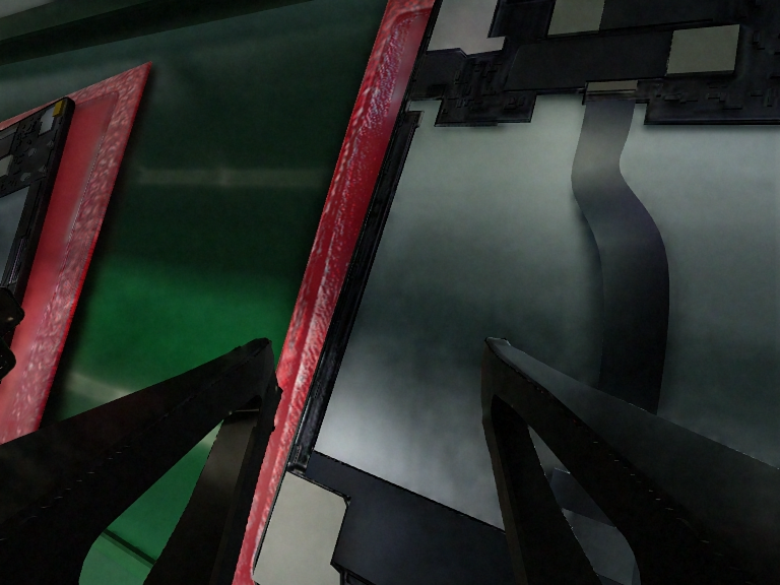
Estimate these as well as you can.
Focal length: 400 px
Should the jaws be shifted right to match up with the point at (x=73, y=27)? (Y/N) N.
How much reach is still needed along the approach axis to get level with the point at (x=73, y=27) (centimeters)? 29.5 centimeters.
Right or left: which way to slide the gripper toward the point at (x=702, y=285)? Right.
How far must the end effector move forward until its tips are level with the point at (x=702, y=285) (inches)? 0.9 inches.
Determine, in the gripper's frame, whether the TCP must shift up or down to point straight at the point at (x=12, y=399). Down.
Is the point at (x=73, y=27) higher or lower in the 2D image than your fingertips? Higher.
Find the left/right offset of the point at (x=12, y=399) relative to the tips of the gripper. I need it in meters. Left 0.201 meters.
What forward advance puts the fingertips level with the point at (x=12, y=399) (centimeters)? 8.9 centimeters.
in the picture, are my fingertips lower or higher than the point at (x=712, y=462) Higher.
